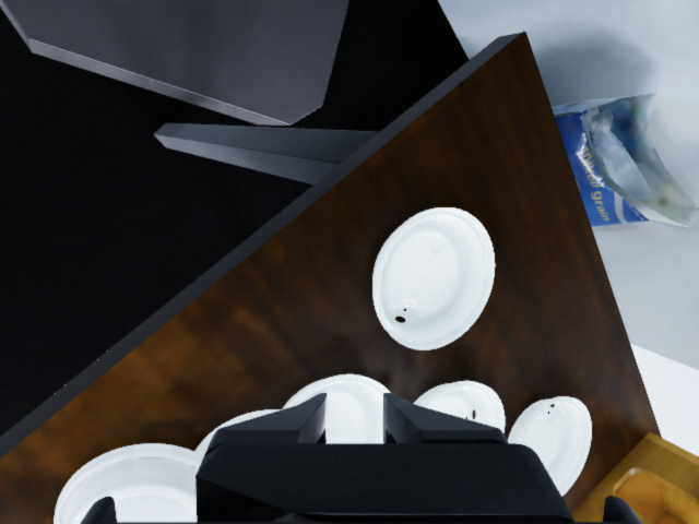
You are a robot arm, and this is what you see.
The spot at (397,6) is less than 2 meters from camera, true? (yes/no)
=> yes
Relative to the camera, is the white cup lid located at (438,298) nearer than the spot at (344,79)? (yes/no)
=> yes
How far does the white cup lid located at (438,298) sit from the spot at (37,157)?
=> The straight-line distance between the spot at (37,157) and the white cup lid located at (438,298) is 1.09 meters.
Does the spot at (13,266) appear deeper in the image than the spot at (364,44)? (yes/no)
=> no
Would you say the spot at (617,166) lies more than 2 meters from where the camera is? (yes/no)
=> no
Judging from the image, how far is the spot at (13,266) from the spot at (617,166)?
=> A string stretched from the spot at (13,266) to the spot at (617,166) would measure 1.33 meters.
